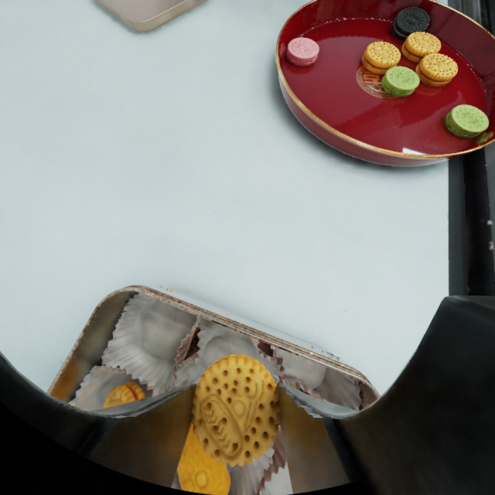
Is the green cookie seen at (473, 119) further left than the gripper is?
nope
Do we move right or left to line up with the pink cookie seen at (300, 55)? Tell me briefly.
Right, that's it.
What's the fingertip-to-target distance if the target is the metal cookie box seen at (101, 324)? Answer in a sentence.
It's 3.9 inches.
If the end effector travels 5.4 inches straight along where it's pointed, does it stop short of the pink cookie seen at (300, 55)?
yep
